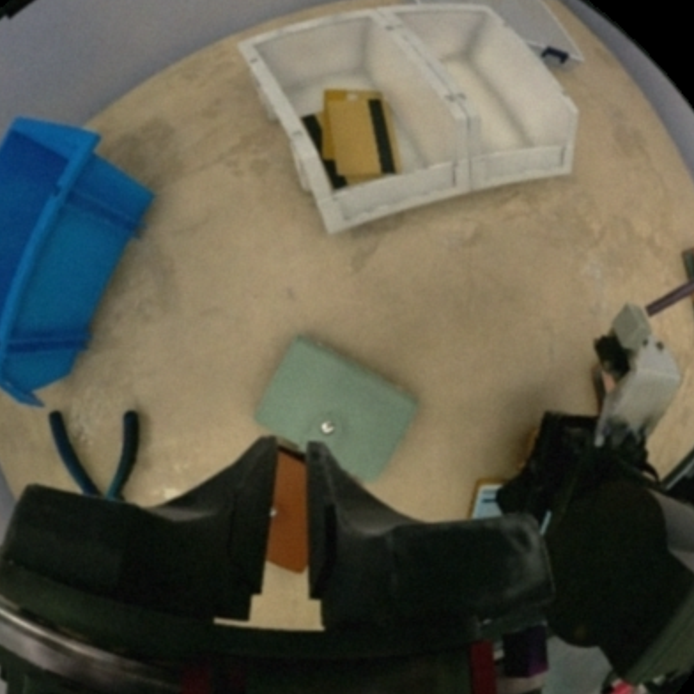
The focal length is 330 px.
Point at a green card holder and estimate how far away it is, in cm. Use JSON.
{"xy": [374, 431], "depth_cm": 23.8}
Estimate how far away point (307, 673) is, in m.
0.02
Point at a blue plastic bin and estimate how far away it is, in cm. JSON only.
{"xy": [30, 323], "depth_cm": 20.7}
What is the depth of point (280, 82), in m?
0.21
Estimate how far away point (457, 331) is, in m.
0.25
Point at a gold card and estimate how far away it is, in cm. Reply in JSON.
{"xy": [358, 117], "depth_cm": 22.0}
